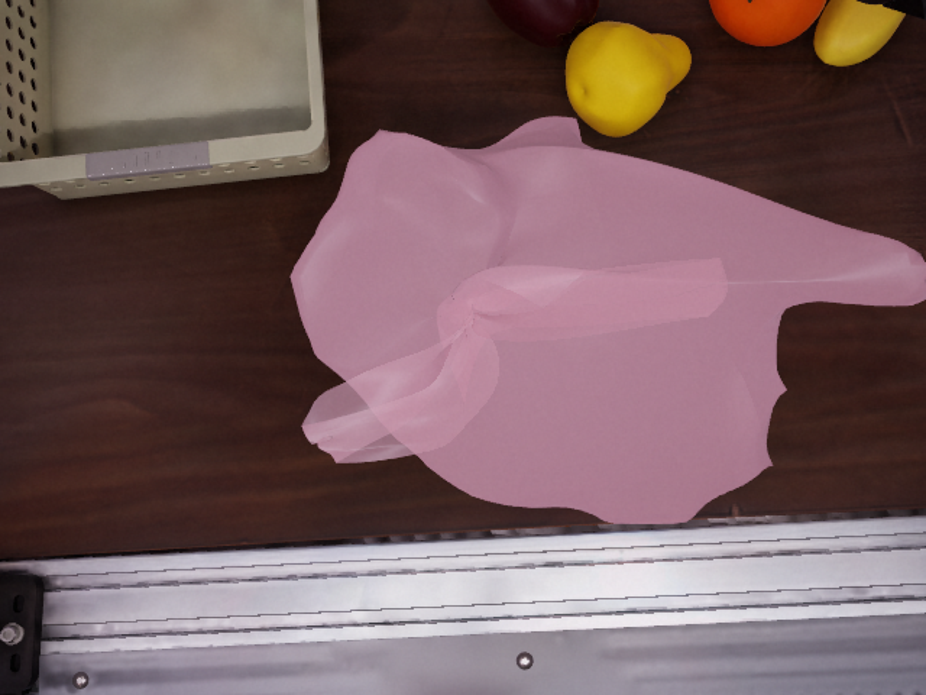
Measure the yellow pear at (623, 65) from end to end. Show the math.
Real span ≈ 6.4 cm
Edge pixels: (582, 118), (649, 33)
Span in pixels = √((649 - 582)² + (118 - 33)²) = 108 px
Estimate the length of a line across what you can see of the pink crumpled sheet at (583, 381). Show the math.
Real span ≈ 19.7 cm
Edge pixels: (552, 506), (640, 159)
Span in pixels = √((640 - 552)² + (506 - 159)²) = 358 px
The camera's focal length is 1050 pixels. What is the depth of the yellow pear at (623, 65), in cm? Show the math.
Distance from the camera = focal length · real span / span in pixels = 1050 · 6.4 / 108 = 62.2 cm
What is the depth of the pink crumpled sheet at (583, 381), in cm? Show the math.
Distance from the camera = focal length · real span / span in pixels = 1050 · 19.7 / 358 = 57.8 cm
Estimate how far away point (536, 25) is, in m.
0.652
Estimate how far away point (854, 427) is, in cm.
64.5
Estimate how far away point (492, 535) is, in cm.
66.2
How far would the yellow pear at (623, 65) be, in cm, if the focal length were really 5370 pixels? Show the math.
Distance from the camera = focal length · real span / span in pixels = 5370 · 6.4 / 108 = 318.2 cm
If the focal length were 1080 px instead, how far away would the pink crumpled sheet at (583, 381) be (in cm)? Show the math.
Distance from the camera = focal length · real span / span in pixels = 1080 · 19.7 / 358 = 59.4 cm
